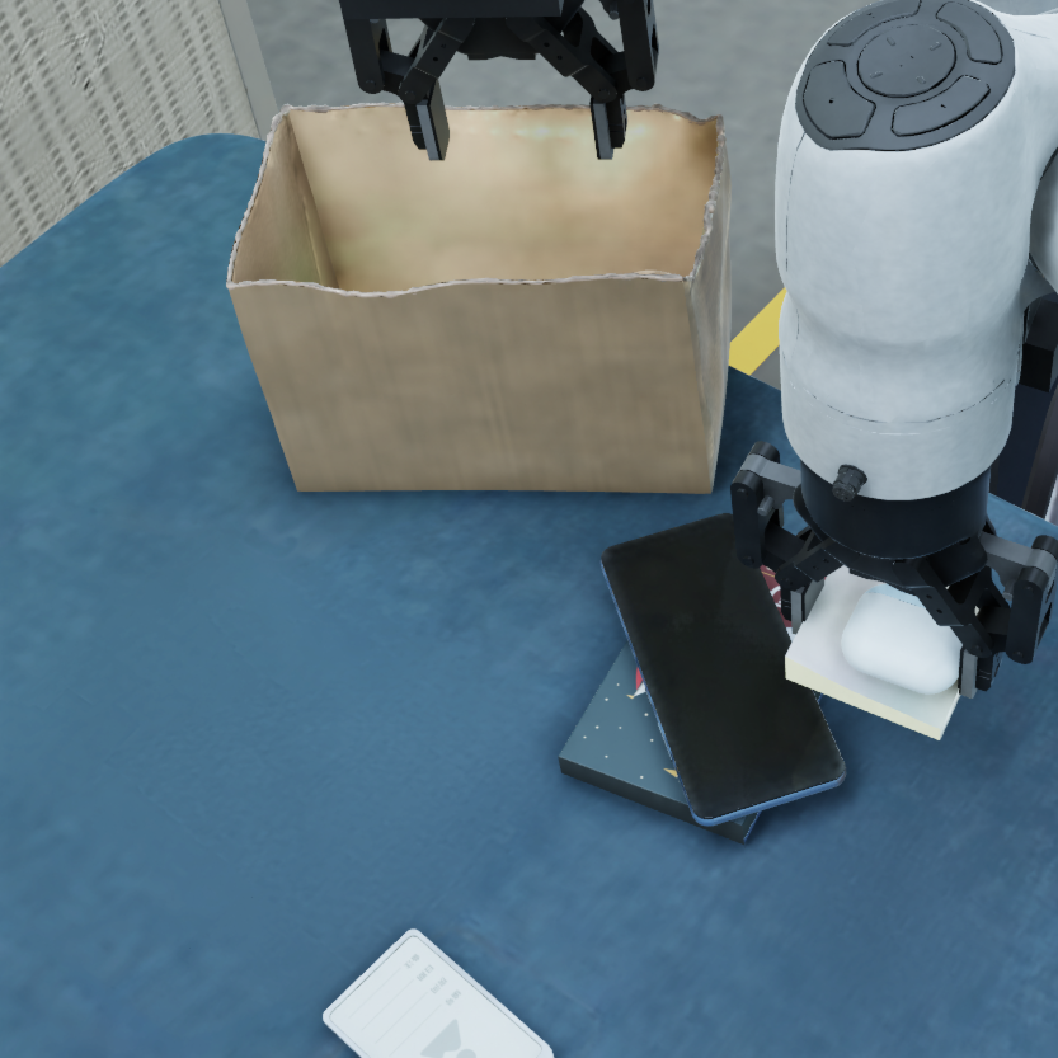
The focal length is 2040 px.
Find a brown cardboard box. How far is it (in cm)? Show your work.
Location: (390, 301)
Opposite edges: (231, 298), (731, 298)
Apparent size = 731 - 231 = 500 px
True size: about 24.7 cm
Distance = focal length * true size / apparent size = 2040 * 24.7 / 500 = 100.8 cm
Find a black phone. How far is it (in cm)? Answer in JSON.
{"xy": [711, 696], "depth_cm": 95.5}
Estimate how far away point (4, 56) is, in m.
1.76
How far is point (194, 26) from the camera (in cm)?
197.1
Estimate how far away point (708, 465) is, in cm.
105.0
